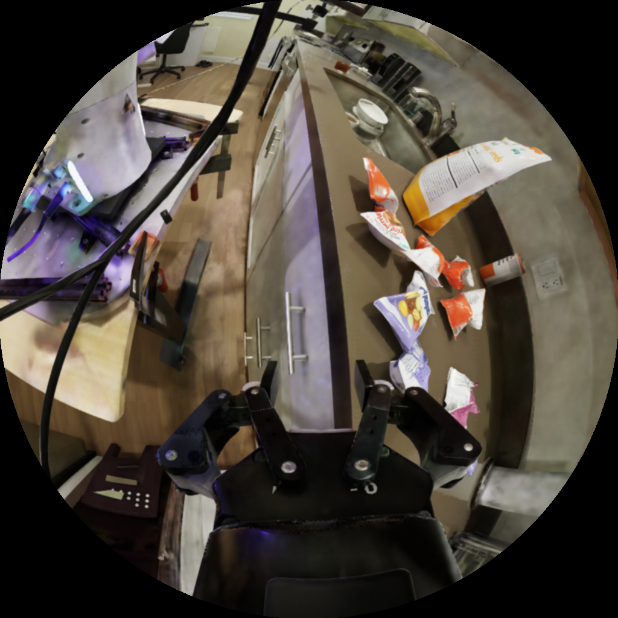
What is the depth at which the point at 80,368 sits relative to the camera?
15.3 centimetres

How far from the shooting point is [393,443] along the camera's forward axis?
0.725 feet

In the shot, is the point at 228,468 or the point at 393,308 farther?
the point at 228,468

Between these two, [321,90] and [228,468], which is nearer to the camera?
[321,90]

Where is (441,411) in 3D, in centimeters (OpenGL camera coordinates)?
(6.8, -5.2, -8.6)

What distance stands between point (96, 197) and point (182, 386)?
3.098 feet

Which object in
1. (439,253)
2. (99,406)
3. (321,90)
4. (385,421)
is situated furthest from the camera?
(321,90)

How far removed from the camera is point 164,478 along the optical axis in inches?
22.96

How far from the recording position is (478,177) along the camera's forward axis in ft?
0.637

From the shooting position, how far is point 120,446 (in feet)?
2.037

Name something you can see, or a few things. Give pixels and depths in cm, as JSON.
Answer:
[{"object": "dark slotted panel", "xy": [136, 476], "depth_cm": 45.6}, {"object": "snack pack", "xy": [389, 201], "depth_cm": 27.8}]

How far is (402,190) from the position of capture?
1.170ft

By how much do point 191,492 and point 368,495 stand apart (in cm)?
7.7

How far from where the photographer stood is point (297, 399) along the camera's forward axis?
14.19 inches

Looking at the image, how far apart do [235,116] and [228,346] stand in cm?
95.9

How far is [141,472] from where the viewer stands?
1.620ft

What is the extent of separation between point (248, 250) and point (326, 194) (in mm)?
830

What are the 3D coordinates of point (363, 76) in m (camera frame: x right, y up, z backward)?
(0.310, 1.317, -0.664)
